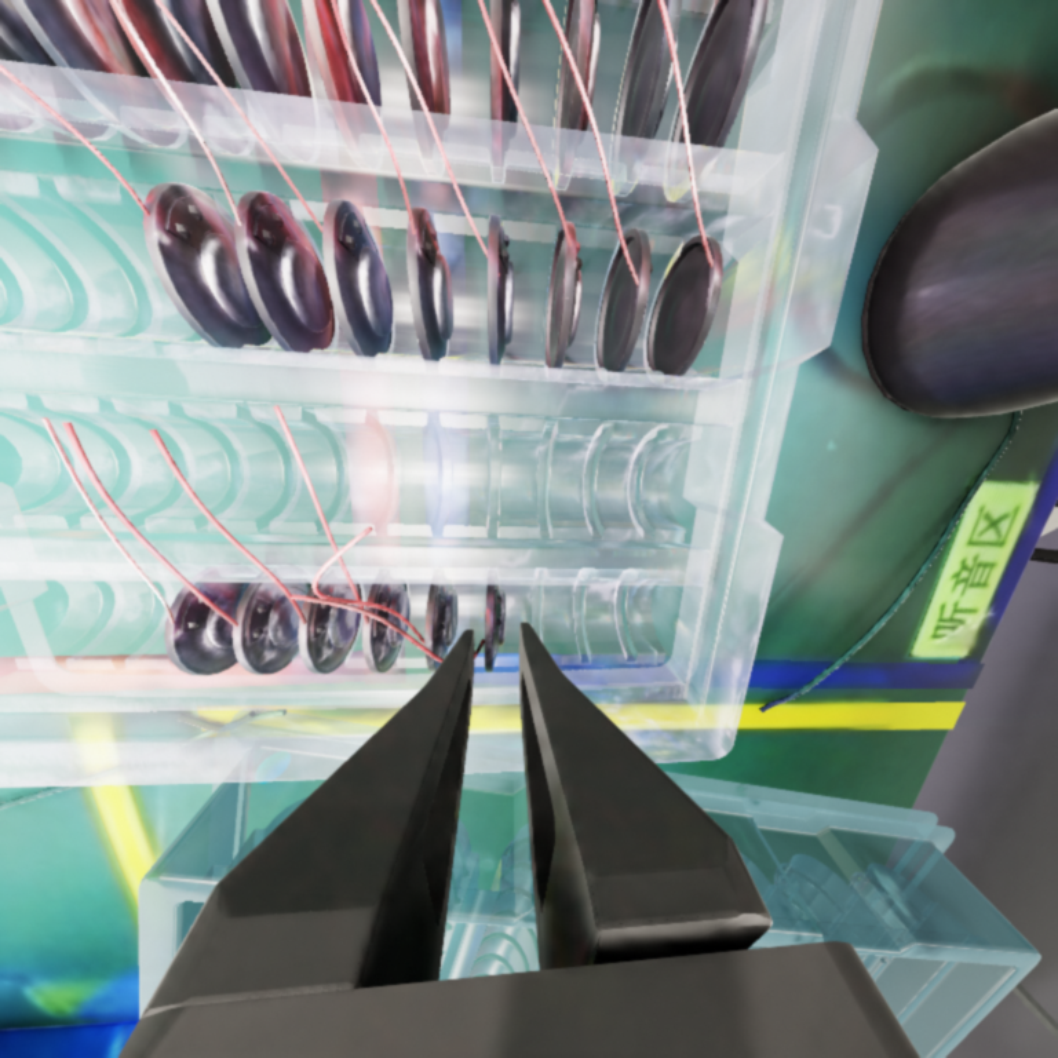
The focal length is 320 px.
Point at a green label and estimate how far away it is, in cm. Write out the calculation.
Position in the image: (971, 593)
Edge pixels: (937, 657), (1009, 481)
Apparent span = √((1009 − 937)² + (657 − 481)²) = 190 px
Actual span ≈ 9.8 cm
Distance = focal length × actual span / apparent span = 320 × 9.8 / 190 = 16.5 cm
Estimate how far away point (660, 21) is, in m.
0.077
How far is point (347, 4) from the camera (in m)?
0.074
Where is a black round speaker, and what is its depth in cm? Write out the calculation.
Position in the image: (493, 635)
Edge pixels: (485, 670), (500, 588)
Apparent span = √((500 − 485)² + (670 − 588)²) = 83 px
Actual span ≈ 2.9 cm
Distance = focal length × actual span / apparent span = 320 × 2.9 / 83 = 11.2 cm
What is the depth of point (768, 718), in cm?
18.1
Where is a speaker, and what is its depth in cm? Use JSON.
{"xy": [671, 335], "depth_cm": 10.7}
